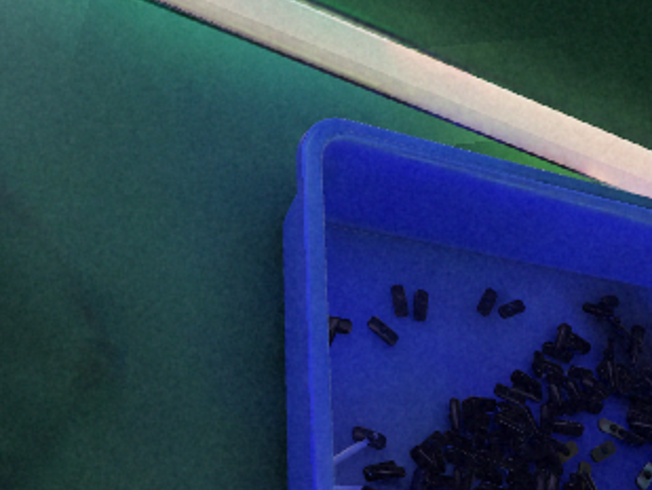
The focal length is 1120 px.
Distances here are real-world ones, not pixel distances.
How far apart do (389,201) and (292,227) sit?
5.4 centimetres

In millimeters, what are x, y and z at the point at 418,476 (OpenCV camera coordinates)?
(41, 102, 493)

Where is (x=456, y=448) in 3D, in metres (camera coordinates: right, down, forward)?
(0.060, 0.094, 0.511)

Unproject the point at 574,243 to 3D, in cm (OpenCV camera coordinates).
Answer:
(13.1, -0.1, 58.2)

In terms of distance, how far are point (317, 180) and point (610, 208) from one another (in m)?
0.17

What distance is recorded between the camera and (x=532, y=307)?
1.901ft

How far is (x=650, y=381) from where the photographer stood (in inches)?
23.11

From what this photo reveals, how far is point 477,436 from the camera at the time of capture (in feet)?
1.72

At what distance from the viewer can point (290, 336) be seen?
49.4cm

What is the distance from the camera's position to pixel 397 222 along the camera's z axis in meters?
0.55

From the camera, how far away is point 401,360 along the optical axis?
1.729ft

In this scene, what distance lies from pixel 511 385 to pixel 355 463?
0.10m

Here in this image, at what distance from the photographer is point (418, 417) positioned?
517mm

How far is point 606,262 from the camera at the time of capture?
60.0 centimetres

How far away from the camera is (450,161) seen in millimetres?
518
